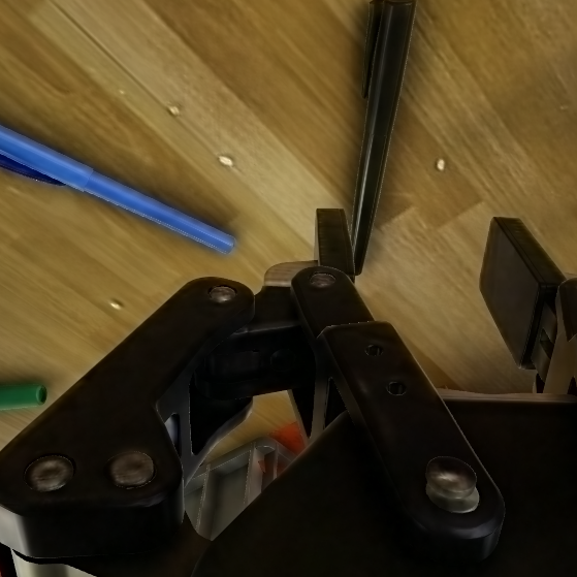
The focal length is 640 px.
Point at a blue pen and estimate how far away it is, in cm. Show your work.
Pixel: (99, 185)
Endpoints: (88, 180), (233, 247)
Apparent size = √((233 − 88)² + (247 − 180)²) = 160 px
Actual size ≈ 7.3 cm
Distance from the camera = focal length × actual size ÷ apparent size = 640 × 7.3 ÷ 160 = 29.2 cm
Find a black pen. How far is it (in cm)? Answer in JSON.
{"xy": [369, 200], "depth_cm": 29.2}
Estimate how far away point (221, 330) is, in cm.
11.1
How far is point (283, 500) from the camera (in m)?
0.079
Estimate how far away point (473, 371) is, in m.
0.380
